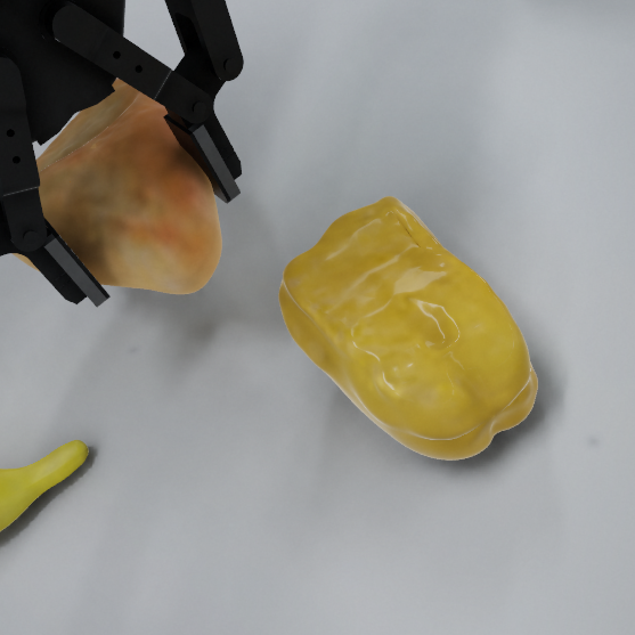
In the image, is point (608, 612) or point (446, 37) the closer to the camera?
point (608, 612)

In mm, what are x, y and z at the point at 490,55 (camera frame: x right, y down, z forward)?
(89, -135, 399)

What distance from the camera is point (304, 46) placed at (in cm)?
47.0

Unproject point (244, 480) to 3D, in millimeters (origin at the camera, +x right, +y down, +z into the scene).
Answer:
(-28, 62, 294)

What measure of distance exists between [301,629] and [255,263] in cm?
17.1

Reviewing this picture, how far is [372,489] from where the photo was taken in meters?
0.273

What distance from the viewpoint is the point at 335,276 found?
264 mm

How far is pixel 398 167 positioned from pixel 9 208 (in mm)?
189

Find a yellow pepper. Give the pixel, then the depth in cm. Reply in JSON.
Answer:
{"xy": [377, 296], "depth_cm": 25.5}

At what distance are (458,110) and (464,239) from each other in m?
0.088

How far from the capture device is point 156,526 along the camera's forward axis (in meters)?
0.295

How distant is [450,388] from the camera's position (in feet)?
0.770

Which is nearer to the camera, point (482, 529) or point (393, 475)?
point (482, 529)

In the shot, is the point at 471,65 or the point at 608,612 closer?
the point at 608,612

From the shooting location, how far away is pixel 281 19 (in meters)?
0.501

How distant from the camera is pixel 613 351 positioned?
27.3 cm

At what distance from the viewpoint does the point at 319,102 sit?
0.428 m

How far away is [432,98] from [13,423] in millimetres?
260
